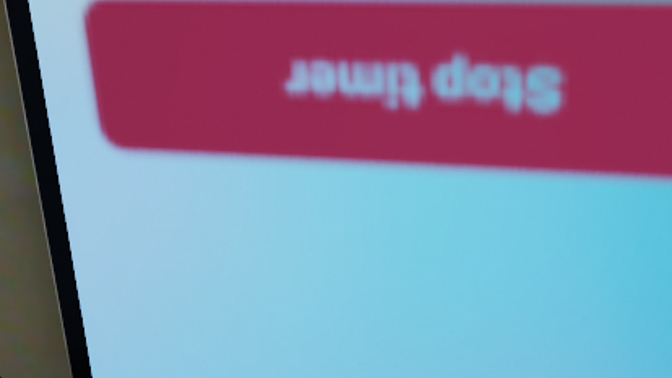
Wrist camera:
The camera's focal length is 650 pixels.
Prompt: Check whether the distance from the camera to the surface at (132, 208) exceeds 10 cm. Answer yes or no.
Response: no

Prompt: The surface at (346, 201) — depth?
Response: approximately 5.6 cm

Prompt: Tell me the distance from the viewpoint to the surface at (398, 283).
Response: approximately 5.6 cm

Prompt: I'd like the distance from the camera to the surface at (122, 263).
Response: approximately 6.6 cm

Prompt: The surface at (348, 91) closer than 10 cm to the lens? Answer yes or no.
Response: yes

